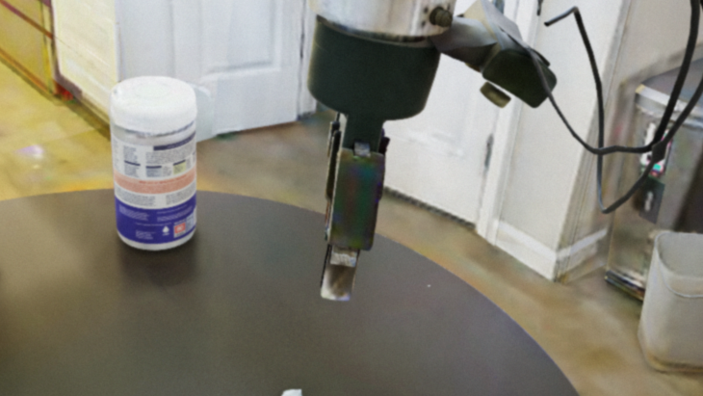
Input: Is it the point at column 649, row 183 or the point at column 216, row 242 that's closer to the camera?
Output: The point at column 216, row 242.
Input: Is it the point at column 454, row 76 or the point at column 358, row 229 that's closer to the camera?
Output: The point at column 358, row 229.
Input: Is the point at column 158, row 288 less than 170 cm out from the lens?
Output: Yes.
